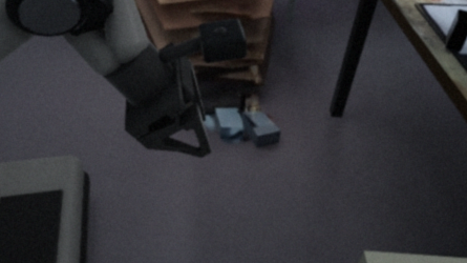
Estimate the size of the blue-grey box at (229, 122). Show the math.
Real size ≈ 11.0 cm
Edge pixels: (229, 108), (229, 138)
Size in pixels = 138 - 108 = 30 px
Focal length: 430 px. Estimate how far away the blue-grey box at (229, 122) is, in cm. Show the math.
Distance = focal length * real size / size in pixels = 430 * 11.0 / 30 = 157.7 cm
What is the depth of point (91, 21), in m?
0.389
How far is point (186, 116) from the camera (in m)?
0.419
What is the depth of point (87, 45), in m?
0.397
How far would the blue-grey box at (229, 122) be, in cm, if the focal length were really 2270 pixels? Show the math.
Distance = focal length * real size / size in pixels = 2270 * 11.0 / 30 = 832.3 cm
